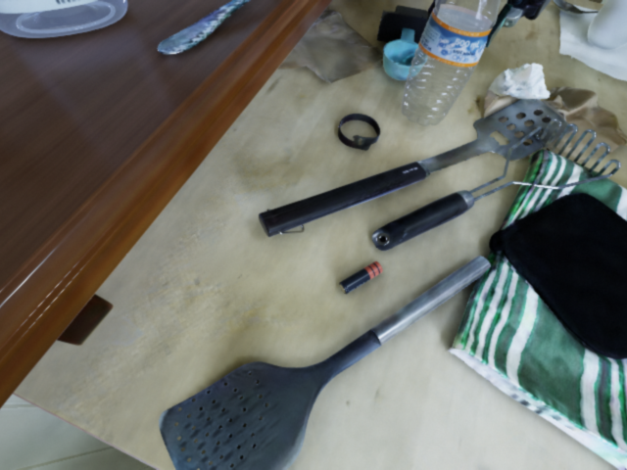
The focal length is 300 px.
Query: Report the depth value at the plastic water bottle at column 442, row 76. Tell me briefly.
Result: Around 369 mm.
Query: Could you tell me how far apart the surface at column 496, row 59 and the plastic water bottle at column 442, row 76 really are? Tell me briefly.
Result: Estimated: 273 mm.
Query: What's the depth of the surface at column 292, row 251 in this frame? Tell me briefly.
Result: Close to 345 mm.
